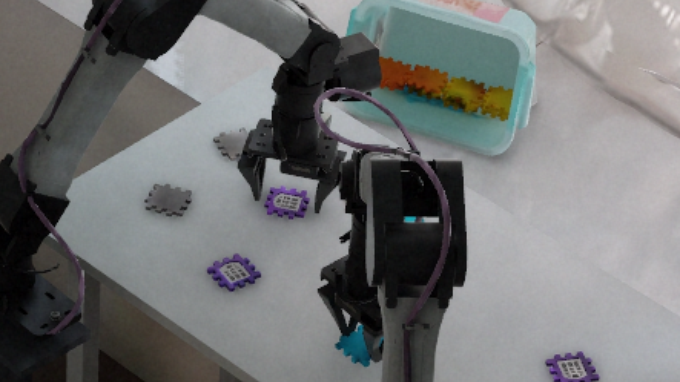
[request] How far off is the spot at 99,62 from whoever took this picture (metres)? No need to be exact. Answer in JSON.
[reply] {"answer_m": 2.5}
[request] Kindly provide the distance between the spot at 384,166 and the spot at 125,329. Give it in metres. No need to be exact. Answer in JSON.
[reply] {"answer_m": 1.3}
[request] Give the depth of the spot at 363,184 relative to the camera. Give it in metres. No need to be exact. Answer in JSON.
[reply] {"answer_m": 2.4}
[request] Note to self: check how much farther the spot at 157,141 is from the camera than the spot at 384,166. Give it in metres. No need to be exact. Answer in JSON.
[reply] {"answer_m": 0.7}
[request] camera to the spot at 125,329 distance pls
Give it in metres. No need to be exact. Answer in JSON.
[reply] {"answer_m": 3.5}
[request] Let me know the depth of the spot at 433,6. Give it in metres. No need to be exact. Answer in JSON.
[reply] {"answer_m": 3.1}
